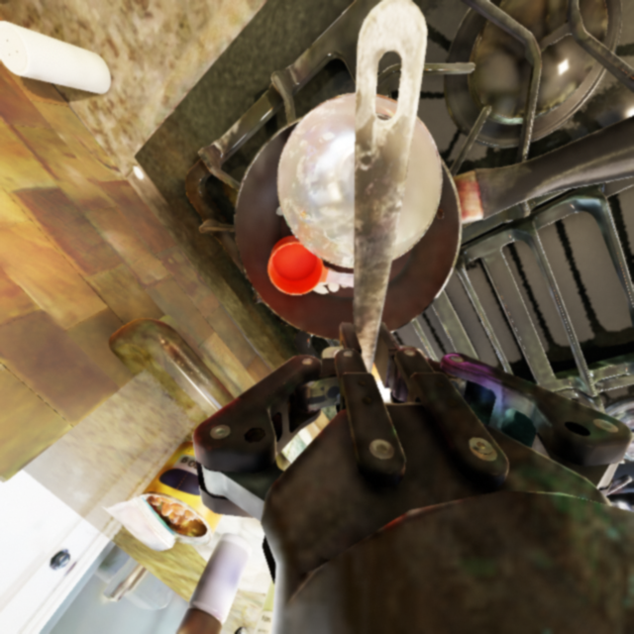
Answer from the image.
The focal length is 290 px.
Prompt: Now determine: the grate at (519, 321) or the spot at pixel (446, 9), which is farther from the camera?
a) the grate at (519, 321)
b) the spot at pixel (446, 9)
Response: a)

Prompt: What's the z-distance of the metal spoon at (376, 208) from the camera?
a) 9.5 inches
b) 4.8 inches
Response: b)

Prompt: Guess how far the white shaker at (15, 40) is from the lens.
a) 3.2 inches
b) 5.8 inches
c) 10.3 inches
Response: c)

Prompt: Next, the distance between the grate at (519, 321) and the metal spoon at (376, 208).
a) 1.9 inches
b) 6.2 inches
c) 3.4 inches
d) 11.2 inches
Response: d)

